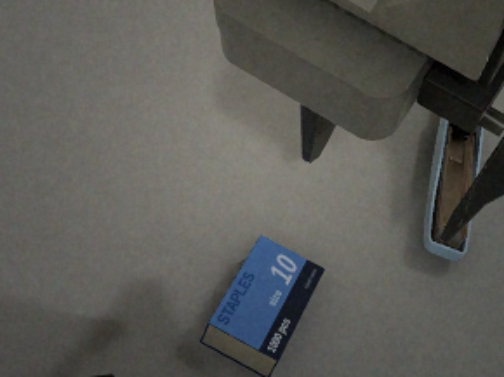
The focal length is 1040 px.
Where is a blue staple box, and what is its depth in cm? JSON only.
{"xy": [280, 301], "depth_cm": 38.7}
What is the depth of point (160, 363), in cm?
37.1
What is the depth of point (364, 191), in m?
0.459
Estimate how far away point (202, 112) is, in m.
0.464
